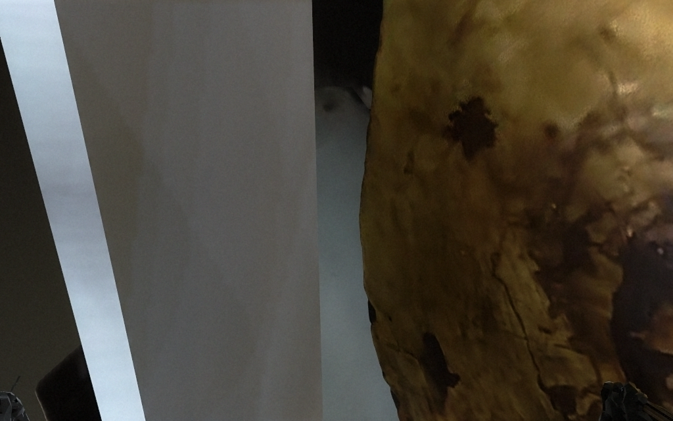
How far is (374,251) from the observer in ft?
1.812

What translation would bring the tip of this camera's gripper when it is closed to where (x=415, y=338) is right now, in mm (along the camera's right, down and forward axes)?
(71, 76, 410)

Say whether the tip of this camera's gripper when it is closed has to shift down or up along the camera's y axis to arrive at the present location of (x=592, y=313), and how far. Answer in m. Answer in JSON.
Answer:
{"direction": "down", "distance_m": 0.023}

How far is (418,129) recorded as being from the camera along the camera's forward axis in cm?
45.4

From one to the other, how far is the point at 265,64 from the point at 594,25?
11.96 inches

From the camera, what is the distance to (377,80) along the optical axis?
1.642 feet

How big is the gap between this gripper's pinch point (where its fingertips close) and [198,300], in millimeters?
67

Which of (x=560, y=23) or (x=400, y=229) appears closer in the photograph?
(x=560, y=23)

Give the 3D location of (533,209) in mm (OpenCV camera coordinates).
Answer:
(119, -1, 355)

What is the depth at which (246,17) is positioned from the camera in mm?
36

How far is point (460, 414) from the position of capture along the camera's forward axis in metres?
0.459

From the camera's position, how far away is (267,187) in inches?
1.70

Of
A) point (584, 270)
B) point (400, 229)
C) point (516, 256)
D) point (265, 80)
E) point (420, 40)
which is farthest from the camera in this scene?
point (400, 229)

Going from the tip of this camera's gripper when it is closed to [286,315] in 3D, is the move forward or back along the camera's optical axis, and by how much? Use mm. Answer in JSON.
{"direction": "back", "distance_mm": 44}

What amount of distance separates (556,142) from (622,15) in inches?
2.95

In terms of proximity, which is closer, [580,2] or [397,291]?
[580,2]

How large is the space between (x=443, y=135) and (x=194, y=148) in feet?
1.333

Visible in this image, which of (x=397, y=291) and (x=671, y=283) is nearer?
(x=671, y=283)

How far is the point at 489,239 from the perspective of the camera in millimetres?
397

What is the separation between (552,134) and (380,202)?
0.699 feet

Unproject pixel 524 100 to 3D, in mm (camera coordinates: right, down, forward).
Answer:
(111, -65, 350)

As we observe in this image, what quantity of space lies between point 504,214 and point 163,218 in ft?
1.211

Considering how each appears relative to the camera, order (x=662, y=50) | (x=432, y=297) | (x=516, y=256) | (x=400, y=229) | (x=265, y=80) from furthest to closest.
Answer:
1. (x=400, y=229)
2. (x=432, y=297)
3. (x=516, y=256)
4. (x=662, y=50)
5. (x=265, y=80)

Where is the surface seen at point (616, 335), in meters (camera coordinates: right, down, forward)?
(0.148, 0.066, 0.311)

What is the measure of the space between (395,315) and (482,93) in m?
0.230

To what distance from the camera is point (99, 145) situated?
2.4cm

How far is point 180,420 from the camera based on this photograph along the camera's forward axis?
0.113 ft
